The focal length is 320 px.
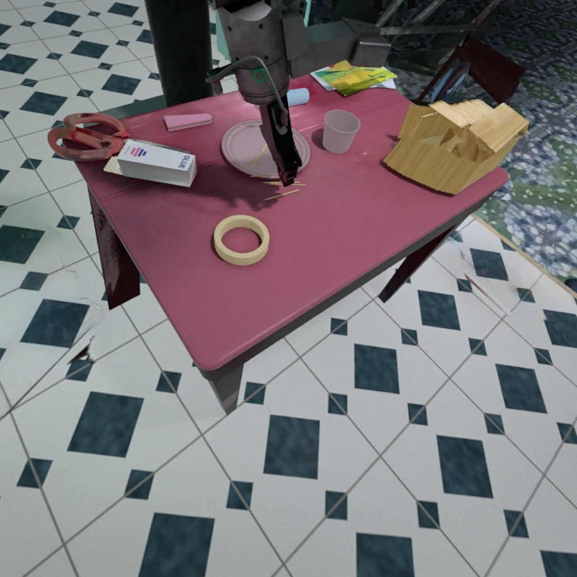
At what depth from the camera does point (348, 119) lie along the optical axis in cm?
58.0

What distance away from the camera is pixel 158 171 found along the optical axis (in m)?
0.472

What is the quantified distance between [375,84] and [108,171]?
1.960ft

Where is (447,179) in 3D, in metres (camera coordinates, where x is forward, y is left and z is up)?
(0.539, -0.271, 0.186)

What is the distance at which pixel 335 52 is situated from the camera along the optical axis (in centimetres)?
33.4

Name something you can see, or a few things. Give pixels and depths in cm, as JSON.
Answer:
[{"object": "stick house model", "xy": [478, 136], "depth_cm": 53.4}, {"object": "pink sanding block", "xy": [190, 121], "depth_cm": 55.7}, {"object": "white glue box", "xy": [184, 171], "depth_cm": 46.8}, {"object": "cup", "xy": [336, 125], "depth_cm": 59.4}, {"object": "red handled scissors", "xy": [73, 131], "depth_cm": 49.5}]

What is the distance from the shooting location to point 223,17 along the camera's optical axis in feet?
0.905

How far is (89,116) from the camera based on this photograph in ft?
1.718

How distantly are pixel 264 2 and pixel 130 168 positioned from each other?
305mm

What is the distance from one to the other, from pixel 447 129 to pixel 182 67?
59.1 centimetres

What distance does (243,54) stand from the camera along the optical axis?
29.7cm

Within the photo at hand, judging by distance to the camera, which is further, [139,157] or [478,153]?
[478,153]

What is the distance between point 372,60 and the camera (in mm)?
351

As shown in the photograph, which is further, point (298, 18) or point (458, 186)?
point (458, 186)

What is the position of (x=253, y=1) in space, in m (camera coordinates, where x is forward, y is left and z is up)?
(0.269, 0.030, 0.244)

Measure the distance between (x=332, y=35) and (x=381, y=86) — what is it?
0.472m

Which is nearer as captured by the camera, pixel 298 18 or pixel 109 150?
pixel 298 18

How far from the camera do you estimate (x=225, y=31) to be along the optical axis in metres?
0.289
